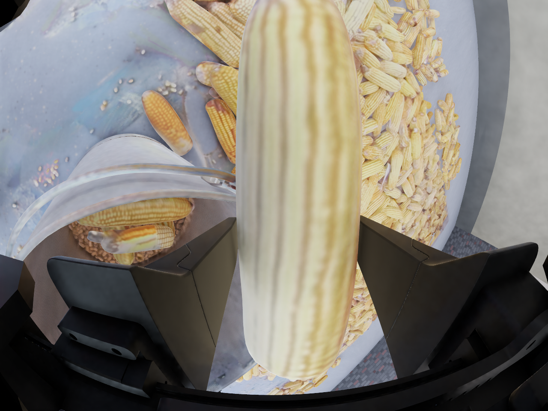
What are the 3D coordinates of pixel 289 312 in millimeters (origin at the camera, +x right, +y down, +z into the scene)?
(6, 43, 88)

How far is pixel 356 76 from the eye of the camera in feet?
0.261

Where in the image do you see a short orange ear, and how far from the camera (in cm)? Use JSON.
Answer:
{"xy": [178, 137], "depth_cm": 39.9}

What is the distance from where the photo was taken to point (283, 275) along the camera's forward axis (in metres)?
0.085

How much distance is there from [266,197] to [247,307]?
0.181 ft

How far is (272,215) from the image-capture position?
8.1 cm

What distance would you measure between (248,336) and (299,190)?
7.9cm

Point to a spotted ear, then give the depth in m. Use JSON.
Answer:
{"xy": [224, 47], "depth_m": 0.370}

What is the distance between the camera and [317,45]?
66mm

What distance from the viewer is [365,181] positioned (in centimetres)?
85.8

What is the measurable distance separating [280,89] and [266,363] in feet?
0.397

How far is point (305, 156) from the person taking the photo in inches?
2.89

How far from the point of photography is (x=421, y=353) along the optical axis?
5.2 centimetres

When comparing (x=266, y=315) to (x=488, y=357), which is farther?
(x=266, y=315)

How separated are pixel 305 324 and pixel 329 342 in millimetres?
20

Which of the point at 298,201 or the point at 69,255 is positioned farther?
the point at 69,255

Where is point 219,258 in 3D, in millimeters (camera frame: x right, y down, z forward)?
(-19, 18, 79)

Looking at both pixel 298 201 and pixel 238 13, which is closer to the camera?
pixel 298 201

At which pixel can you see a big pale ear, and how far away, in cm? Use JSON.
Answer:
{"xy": [293, 239], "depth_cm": 8.1}

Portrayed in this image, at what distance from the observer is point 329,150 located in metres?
0.074
